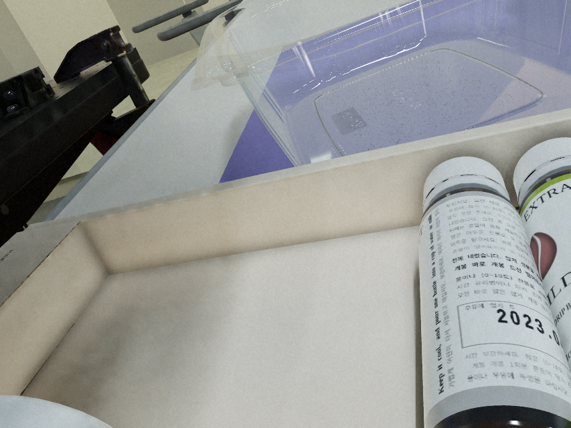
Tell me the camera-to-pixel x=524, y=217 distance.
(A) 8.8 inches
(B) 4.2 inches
B
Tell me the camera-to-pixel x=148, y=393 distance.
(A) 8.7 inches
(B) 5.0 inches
B
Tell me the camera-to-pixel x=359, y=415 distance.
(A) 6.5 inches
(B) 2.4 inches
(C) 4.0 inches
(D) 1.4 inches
C
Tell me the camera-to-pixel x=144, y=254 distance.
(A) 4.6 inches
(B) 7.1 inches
B
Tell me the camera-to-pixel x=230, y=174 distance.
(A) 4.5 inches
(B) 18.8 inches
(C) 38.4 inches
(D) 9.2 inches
D
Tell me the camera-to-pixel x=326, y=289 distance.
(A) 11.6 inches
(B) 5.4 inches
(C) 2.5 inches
B
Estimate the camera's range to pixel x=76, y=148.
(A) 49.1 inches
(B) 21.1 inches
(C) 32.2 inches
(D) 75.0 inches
B
